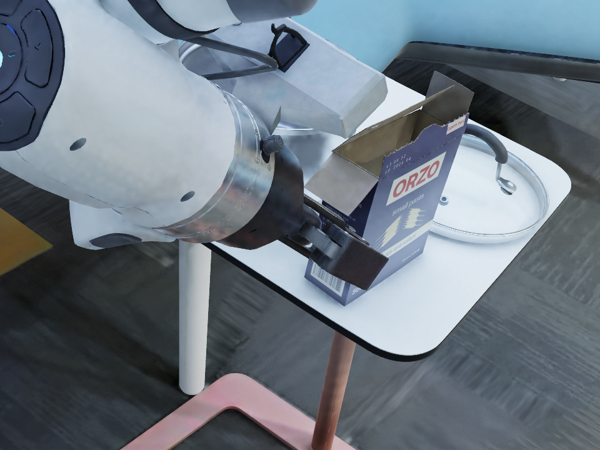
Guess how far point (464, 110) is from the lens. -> 2.4 ft
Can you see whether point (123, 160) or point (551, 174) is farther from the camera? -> Point (551, 174)
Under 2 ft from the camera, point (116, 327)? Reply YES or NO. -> NO
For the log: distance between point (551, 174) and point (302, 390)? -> 2.2 ft
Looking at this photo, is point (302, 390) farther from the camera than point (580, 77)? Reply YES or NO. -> NO
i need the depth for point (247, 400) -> 4.7 ft
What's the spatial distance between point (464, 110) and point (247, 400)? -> 2.7 ft
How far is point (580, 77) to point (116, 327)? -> 3.2 ft
